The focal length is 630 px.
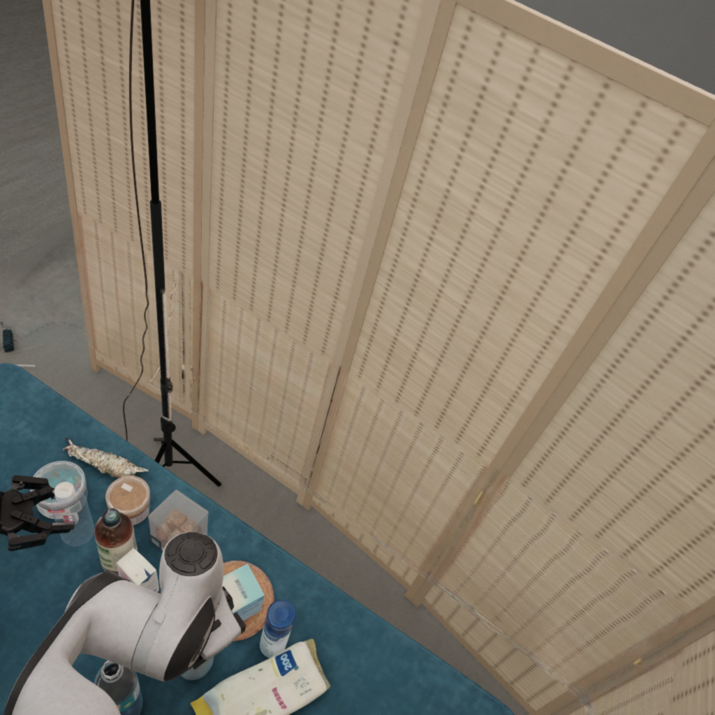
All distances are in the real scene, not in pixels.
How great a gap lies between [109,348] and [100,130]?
34.57 inches

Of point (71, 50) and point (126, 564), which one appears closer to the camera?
point (126, 564)

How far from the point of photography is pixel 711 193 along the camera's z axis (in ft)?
2.874

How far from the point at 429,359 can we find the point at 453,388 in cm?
8.3

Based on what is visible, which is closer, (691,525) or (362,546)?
(691,525)

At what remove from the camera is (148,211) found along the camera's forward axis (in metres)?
1.705

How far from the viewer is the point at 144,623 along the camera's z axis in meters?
0.798

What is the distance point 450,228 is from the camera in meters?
1.199

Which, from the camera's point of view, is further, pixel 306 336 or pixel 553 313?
pixel 306 336

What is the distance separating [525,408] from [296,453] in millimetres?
926

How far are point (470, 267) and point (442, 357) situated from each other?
24.8 cm

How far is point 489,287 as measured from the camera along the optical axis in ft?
3.968

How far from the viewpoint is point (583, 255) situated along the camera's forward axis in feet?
3.450

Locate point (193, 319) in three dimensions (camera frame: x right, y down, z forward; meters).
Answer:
(-0.498, -0.115, 1.910)

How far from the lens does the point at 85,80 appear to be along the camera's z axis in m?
1.537

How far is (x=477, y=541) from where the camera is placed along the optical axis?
1648mm

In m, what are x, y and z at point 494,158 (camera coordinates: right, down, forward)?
(0.231, -0.336, 1.068)

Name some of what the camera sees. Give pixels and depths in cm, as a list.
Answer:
- clear bottle (73, 512): 112.9 cm
- lamp stand (147, 55): 109.9 cm
